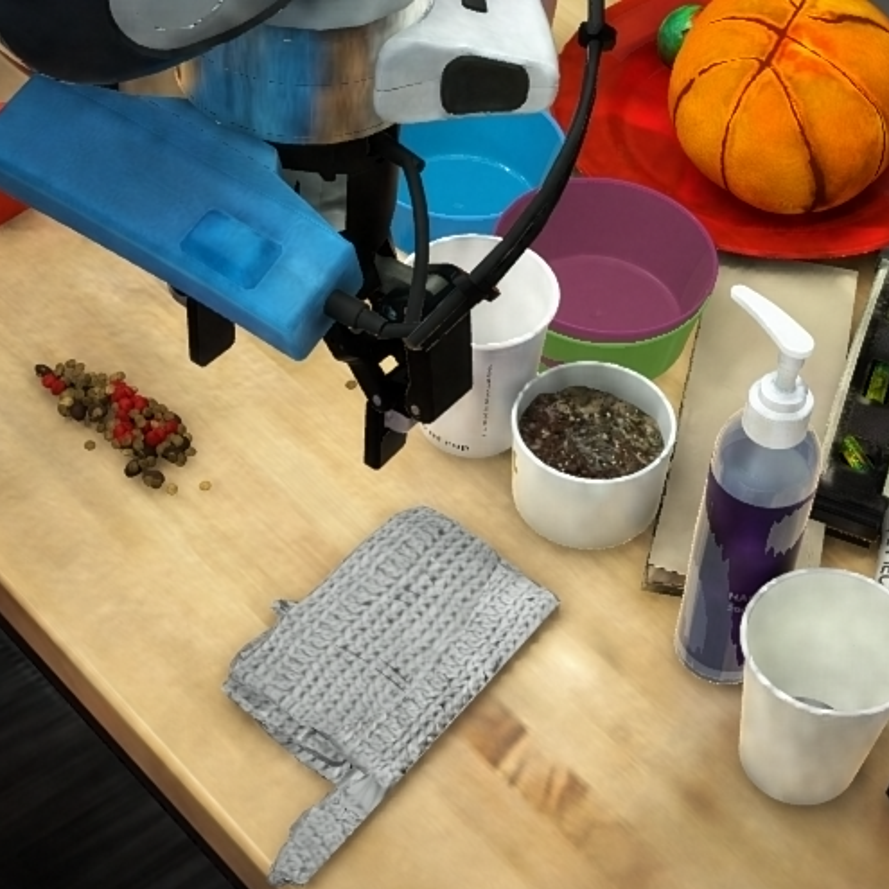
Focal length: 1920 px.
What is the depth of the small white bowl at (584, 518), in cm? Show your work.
Physical size ≈ 9.4 cm
Edge pixels: (594, 361), (594, 549)
Apparent size = 549 − 361 = 188 px
Distance from the camera = focal length × physical size / apparent size = 1920 × 9.4 / 188 = 96.0 cm
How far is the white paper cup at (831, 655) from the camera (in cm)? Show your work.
Physical size ≈ 10.5 cm
Edge pixels: (830, 798), (833, 567)
Apparent size = √((833 − 830)² + (798 − 567)²) = 231 px
Distance from the camera = focal length × physical size / apparent size = 1920 × 10.5 / 231 = 87.3 cm
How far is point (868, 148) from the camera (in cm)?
106.3
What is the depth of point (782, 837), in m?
0.856
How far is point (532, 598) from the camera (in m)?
0.914
